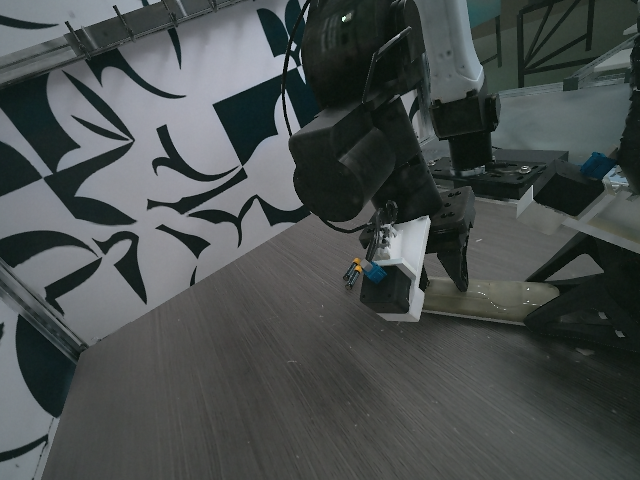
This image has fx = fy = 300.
Distance of the remote control at (506, 305) from the lens, in centimetres? Answer in a sentence.
=> Its depth is about 30.5 centimeters.
Distance of the surface at (563, 203) from the lens, in centimetres? Answer in a sentence.
=> Its depth is about 23.1 centimeters.
Distance of the surface at (499, 130) from the lens, in centimetres? Answer in a sentence.
=> Its depth is about 72.2 centimeters.
Distance of the surface at (565, 299) from the lens, in centimetres? Answer in a sentence.
=> Its depth is about 25.5 centimeters.
Distance of the surface at (583, 89) from the lens, in centimetres? Answer in a sentence.
=> Its depth is about 75.6 centimeters.
Distance of the surface at (452, 409) from the lens, in centimetres? Answer in a sentence.
=> Its depth is about 25.8 centimeters.
Depth to the surface at (508, 269), please. I need it in centimetres. Answer in a sentence.
=> It's roughly 36.6 centimeters from the lens.
